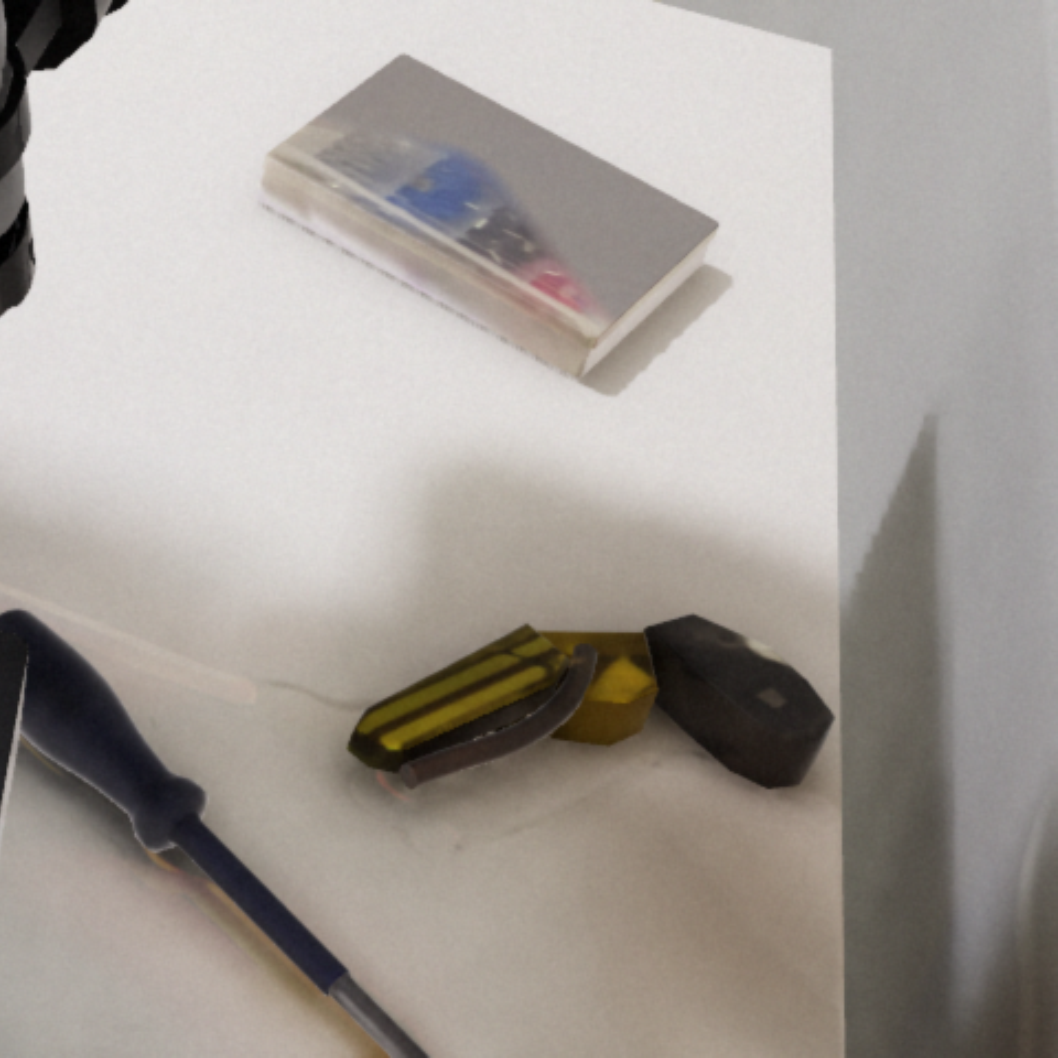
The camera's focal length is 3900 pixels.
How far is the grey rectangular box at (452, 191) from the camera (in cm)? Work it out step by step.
True size ≈ 15.5 cm
Edges: (317, 116), (658, 305)
Apparent size = √((658 - 317)² + (305 - 116)²) = 390 px
Distance from the camera = focal length · true size / apparent size = 3900 · 15.5 / 390 = 155.0 cm
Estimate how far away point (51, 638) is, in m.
1.253
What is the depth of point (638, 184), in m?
1.567
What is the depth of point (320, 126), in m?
1.543
